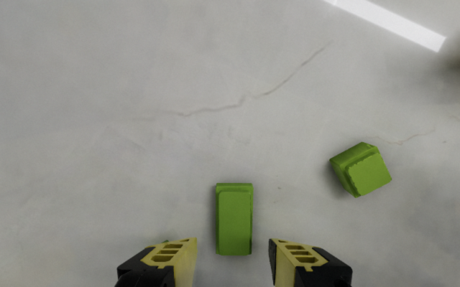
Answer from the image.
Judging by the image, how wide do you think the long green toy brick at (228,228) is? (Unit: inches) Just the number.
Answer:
1.2
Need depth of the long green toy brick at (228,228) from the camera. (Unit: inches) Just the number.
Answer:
7.6
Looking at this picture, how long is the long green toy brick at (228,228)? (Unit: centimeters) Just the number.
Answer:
6.3
